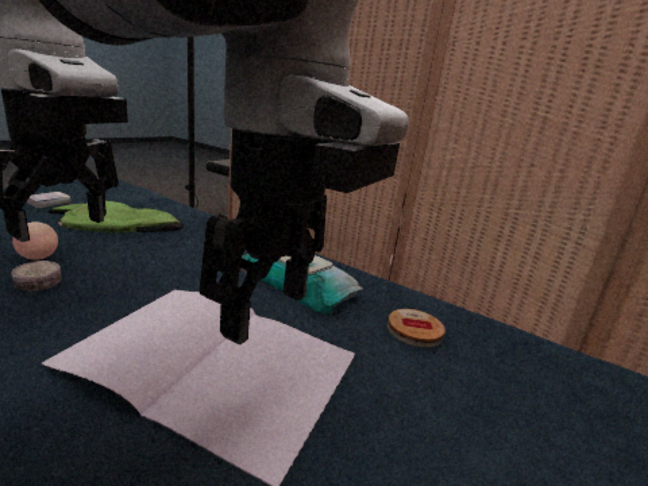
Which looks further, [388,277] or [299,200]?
[388,277]

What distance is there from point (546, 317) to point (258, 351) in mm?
766

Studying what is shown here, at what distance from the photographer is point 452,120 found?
1.019 m

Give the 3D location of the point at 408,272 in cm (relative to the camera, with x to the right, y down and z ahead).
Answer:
(24.8, 8.6, 119.0)

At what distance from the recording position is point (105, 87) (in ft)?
1.260

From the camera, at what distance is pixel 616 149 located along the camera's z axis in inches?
32.05

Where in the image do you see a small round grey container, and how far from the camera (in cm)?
(41,269), 56.6 cm

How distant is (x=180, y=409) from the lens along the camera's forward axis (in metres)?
0.378

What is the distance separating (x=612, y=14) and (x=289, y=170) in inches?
33.60

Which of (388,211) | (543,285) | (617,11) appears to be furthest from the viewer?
(388,211)

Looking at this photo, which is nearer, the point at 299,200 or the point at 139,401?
the point at 299,200

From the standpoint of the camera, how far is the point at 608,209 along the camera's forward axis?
840mm

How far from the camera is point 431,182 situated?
1.089 m

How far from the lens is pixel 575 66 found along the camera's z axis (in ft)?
2.732

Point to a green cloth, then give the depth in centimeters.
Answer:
[139, 220], 81.1 centimeters

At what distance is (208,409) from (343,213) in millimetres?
1005

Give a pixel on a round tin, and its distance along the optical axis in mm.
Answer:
(408,321), 574 mm

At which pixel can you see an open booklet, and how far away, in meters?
[191,388], 0.407 meters

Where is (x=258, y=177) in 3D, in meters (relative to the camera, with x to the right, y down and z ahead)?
(-0.046, -0.046, 0.272)

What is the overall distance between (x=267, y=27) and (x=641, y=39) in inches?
33.50

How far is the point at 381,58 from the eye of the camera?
1132 millimetres
